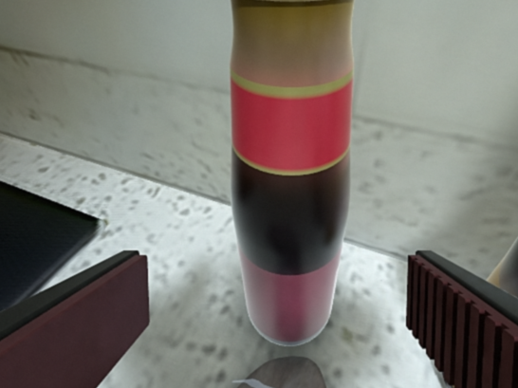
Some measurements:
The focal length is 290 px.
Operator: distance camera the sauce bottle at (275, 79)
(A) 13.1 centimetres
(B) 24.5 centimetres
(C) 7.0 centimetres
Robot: (C)
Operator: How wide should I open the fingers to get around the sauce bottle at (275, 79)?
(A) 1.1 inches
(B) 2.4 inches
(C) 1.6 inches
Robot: (C)
